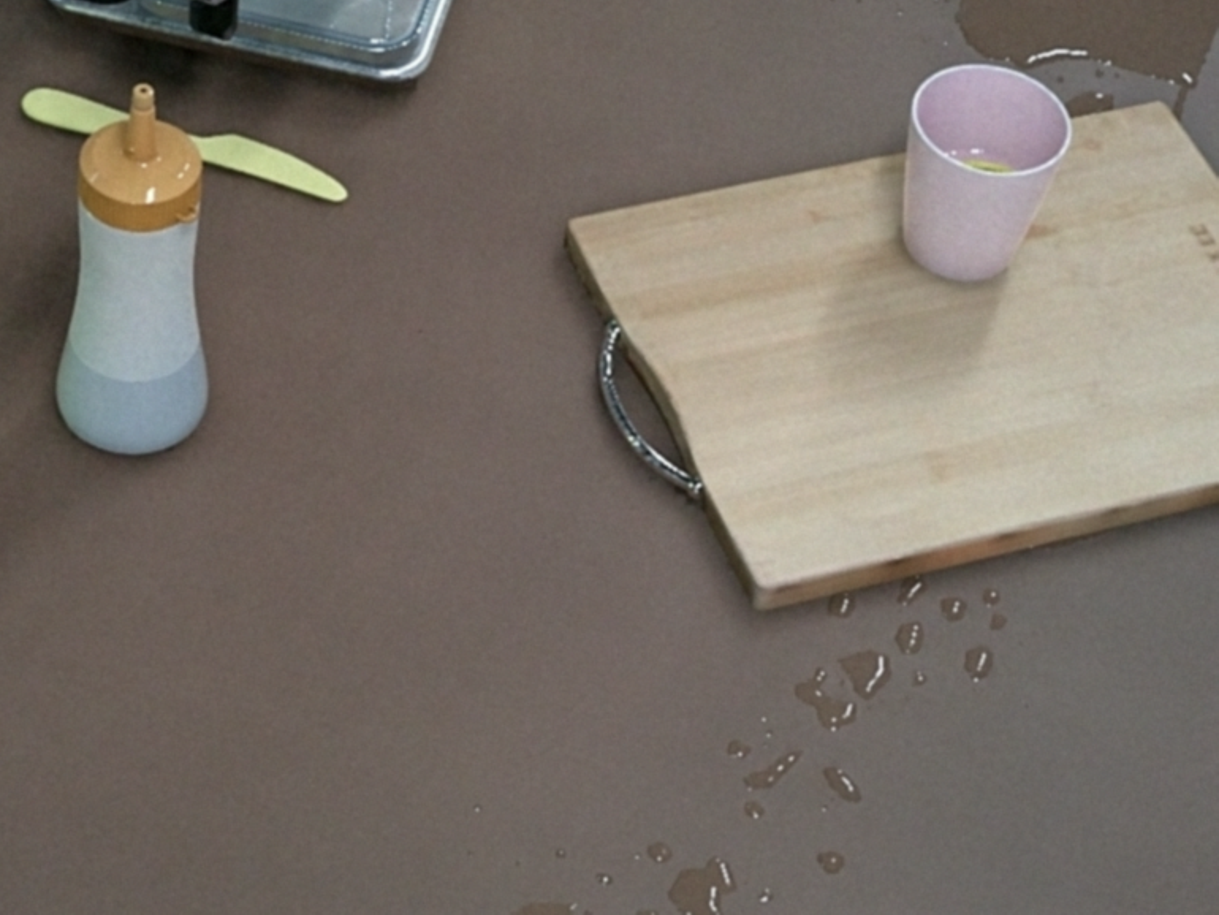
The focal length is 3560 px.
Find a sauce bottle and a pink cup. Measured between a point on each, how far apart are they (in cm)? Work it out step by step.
Sauce bottle: at (162, 374), depth ≈ 160.0 cm
Pink cup: at (979, 114), depth ≈ 172.6 cm
Offset in the image plane ≈ 40.6 cm
Depth offset = 172.6 - 160.0 = 12.6 cm
Straight-line distance = √(offset in the image plane² + depth offset²) = √(40.6² + 12.6²) = 42.5 cm
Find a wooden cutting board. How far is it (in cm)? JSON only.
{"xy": [768, 399], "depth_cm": 166.2}
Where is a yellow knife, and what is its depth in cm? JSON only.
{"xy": [288, 170], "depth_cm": 175.9}
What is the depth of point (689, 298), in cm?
170.3
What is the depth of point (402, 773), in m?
1.519
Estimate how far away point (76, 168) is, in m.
1.755
